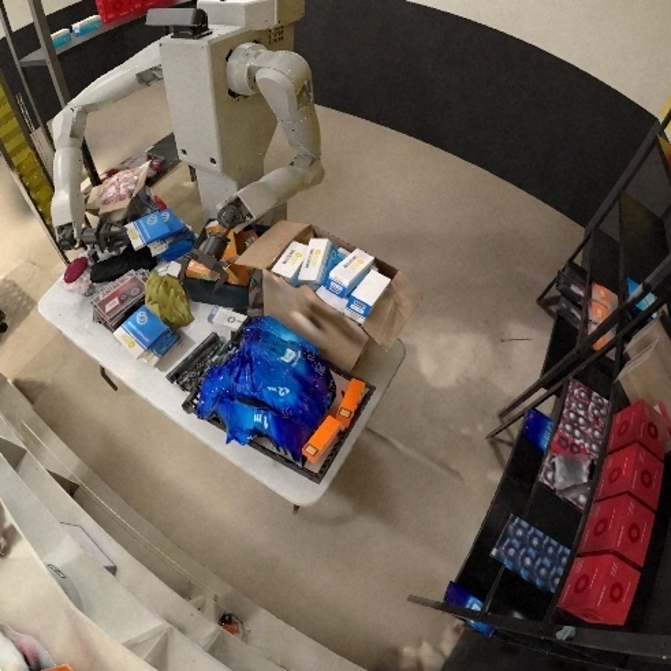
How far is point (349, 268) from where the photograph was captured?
3.048 feet

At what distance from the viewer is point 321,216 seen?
2569 mm

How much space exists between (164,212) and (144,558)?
1.38 metres

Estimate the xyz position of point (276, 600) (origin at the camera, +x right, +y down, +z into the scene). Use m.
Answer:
(-0.228, 1.092, 1.382)

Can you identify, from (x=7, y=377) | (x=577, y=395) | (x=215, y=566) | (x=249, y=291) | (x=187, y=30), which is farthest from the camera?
(x=7, y=377)

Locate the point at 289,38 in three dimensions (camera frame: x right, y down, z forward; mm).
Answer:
(-116, -922, 999)

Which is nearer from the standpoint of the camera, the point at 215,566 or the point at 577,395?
the point at 577,395

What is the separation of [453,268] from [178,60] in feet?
6.59

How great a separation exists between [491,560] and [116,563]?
1.32 meters

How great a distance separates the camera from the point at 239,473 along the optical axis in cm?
165.7

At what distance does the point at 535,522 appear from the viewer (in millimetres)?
995

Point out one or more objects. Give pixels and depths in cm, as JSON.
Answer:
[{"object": "large cardboard box", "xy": [319, 325], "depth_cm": 97.8}, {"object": "blue white box", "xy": [130, 335], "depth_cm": 105.1}]

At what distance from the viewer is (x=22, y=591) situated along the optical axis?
421 mm

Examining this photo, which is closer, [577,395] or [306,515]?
[577,395]

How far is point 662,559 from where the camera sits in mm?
678

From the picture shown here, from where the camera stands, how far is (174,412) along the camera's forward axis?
1025 mm

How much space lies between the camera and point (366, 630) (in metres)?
1.35

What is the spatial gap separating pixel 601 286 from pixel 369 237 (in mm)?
1431
